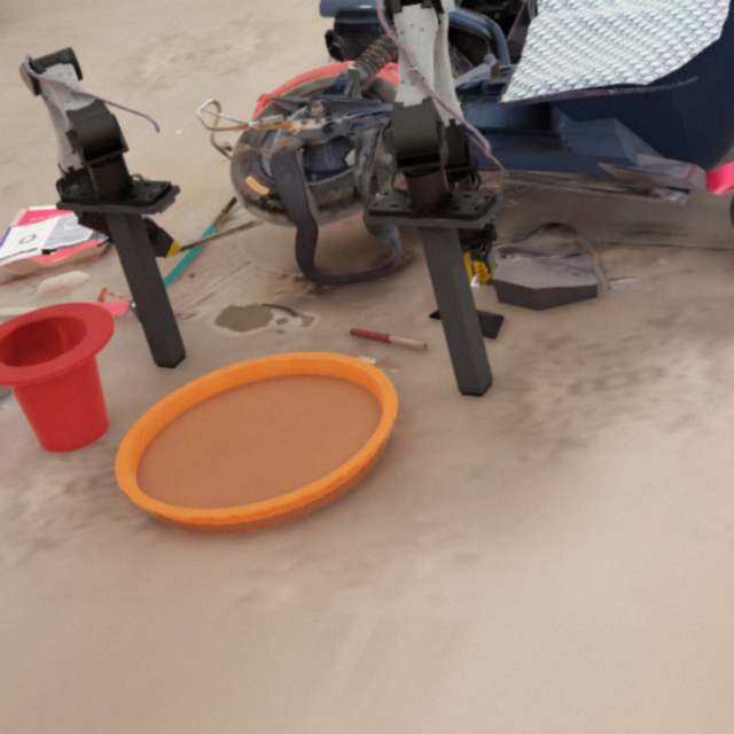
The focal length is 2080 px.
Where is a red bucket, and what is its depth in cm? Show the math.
Pixel: (64, 364)
Edges: (57, 304), (57, 453)
Size in the image = 453 - 304 = 149 px
Actual size: about 25.8 cm
Depth = focal length * actual size / size in the image = 2080 * 25.8 / 149 = 360.2 cm
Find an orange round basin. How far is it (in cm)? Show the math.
Pixel: (234, 455)
Edges: (121, 489), (396, 398)
Size in the image = sqrt((396 - 121)^2 + (489 - 398)^2) = 290 px
Actual size: about 45.6 cm
Depth = focal length * actual size / size in the image = 2080 * 45.6 / 290 = 327.1 cm
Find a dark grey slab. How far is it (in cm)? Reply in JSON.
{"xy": [549, 274], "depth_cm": 357.3}
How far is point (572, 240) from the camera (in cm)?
366.7
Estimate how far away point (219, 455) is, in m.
3.336
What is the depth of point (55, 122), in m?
3.786
